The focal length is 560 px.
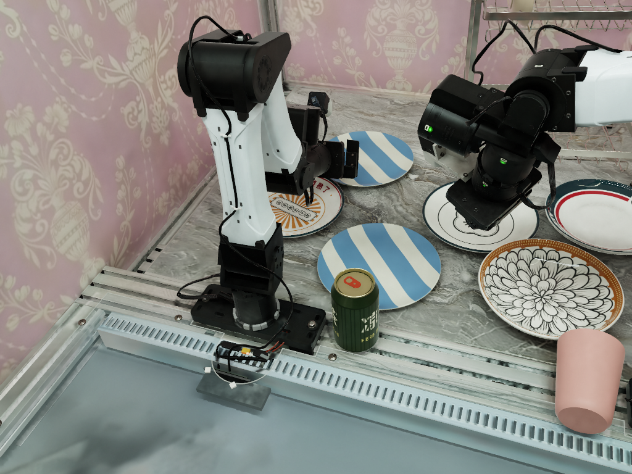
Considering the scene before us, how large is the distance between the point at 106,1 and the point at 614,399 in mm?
912

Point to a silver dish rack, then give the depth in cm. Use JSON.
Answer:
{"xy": [552, 15], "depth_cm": 87.3}

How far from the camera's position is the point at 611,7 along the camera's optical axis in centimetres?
113.1

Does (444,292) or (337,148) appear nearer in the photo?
(444,292)

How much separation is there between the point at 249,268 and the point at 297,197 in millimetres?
339

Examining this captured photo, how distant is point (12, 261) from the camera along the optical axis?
0.800m

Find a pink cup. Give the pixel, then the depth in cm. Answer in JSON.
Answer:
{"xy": [590, 365], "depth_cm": 68.7}

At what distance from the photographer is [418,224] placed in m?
1.016

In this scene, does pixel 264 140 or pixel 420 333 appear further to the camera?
pixel 420 333

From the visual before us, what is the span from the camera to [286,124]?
78.4cm

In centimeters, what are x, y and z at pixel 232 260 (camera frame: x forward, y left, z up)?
(77.7, 11.4, -3.2)

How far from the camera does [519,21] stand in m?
0.953

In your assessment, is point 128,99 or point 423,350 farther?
point 128,99

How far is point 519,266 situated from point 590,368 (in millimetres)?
246

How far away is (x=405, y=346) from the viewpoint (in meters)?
0.819

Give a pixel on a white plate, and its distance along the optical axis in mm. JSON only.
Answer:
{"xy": [539, 298], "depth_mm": 857}

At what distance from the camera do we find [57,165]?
0.850 m

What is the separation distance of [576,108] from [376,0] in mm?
881

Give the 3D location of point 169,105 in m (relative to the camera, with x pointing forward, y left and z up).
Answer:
(1.090, 0.283, 0.253)

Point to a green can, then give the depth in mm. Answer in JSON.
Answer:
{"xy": [361, 292], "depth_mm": 749}

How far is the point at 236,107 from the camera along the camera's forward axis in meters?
0.629
